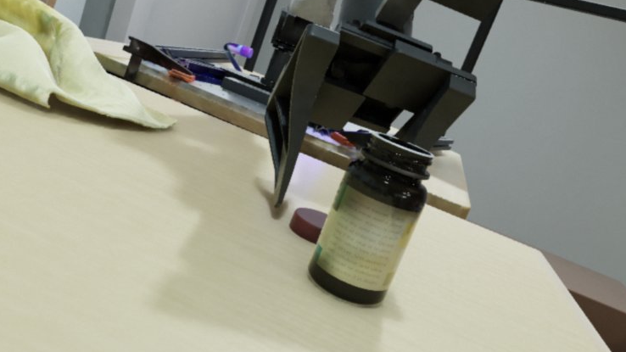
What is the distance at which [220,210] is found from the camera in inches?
14.17

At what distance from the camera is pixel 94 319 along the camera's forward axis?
19.9cm

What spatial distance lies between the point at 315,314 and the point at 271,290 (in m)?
0.025

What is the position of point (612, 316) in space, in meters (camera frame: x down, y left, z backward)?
(0.429, -0.914, -1.682)

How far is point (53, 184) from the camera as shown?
0.301m

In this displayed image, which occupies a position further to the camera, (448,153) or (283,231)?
(448,153)

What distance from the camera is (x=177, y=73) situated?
0.776 meters

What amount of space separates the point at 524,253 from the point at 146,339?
472mm

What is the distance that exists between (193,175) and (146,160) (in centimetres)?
3.6

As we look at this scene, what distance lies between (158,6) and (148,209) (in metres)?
1.799

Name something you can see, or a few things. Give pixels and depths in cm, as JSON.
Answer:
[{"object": "dark brown bottle", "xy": [352, 246], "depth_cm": 28.5}, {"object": "yellow cloth", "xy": [19, 25], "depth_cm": 50.9}]

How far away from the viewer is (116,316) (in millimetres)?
206

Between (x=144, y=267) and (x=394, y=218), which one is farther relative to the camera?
(x=394, y=218)

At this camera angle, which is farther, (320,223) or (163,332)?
(320,223)

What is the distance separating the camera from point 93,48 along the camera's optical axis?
83.4 centimetres

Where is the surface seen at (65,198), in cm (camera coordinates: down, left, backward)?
(1.2, 13.1, -29.0)

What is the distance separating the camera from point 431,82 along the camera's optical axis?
362 millimetres

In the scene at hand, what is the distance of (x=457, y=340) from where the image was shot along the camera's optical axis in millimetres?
300
